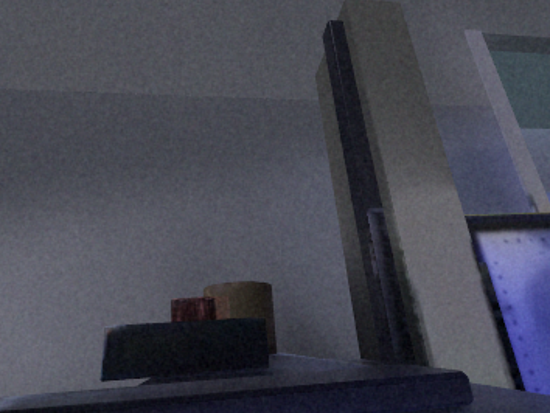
Prompt: Estimate the distance from the camera to pixel 241,407. Report lengths in millimeters.
Response: 58 millimetres

Prompt: What's the depth of pixel 510,401 in this frame? Report lengths in millimeters.
Response: 76 millimetres

Prompt: Please tell me the depth of pixel 103,371 as seen from the camera. Report lengths in millimeters.
Response: 152 millimetres

Prompt: Estimate the distance that separates pixel 103,371 and pixel 513,278. Report lengths in millimeters.
Response: 336 millimetres

Prompt: Checking: how far is pixel 522,359 from my camera right now? Report lengths in millimeters.
Response: 261 millimetres

